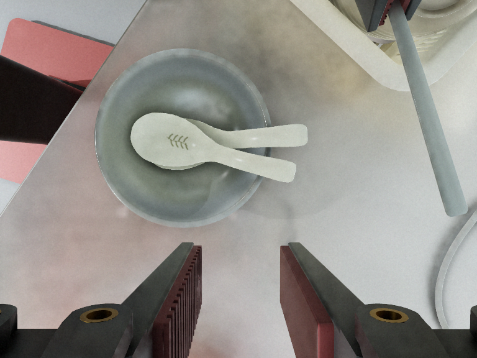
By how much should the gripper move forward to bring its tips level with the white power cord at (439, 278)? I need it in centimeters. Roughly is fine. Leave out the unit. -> 28
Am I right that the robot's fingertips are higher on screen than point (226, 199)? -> no
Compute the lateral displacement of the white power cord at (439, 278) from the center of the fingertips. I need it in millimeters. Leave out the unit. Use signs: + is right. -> +217
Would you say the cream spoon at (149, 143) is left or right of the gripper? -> left
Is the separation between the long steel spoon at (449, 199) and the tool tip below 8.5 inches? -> yes
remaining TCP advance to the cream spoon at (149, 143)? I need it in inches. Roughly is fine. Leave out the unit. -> 11
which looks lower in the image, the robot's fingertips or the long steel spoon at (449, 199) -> the robot's fingertips
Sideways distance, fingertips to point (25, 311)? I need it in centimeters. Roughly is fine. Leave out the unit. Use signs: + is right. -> -24
